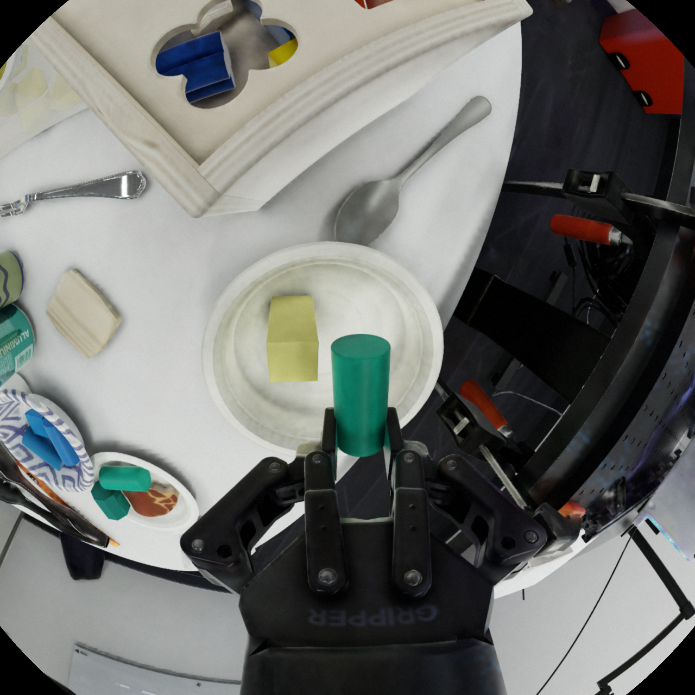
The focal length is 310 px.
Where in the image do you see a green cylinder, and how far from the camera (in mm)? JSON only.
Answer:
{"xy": [357, 435], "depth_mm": 150}

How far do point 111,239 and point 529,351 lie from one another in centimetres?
39.0

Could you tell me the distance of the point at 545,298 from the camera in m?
1.10

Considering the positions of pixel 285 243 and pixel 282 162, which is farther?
pixel 285 243

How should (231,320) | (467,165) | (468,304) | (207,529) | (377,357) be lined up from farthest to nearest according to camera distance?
(468,304) > (467,165) > (231,320) > (377,357) > (207,529)

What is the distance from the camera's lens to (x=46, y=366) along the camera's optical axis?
20.4cm

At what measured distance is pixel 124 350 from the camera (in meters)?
0.22

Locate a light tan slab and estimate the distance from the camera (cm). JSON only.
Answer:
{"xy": [69, 309], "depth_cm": 18.3}

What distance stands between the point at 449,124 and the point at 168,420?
352 mm

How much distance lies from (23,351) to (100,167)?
0.582ft

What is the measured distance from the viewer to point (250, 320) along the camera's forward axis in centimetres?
21.1

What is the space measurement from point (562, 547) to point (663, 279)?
0.16m

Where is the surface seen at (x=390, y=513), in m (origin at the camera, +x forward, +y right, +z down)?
(0.123, 0.019, 0.074)

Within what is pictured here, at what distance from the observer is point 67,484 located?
232 mm

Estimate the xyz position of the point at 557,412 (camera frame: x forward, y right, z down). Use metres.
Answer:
(0.968, 0.807, 0.249)

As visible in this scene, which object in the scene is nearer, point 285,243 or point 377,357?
point 377,357

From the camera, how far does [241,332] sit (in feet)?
0.69

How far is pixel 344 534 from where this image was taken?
0.09 m

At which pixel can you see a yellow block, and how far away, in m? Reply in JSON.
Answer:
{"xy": [287, 332], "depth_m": 0.175}

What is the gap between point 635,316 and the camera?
12.0cm
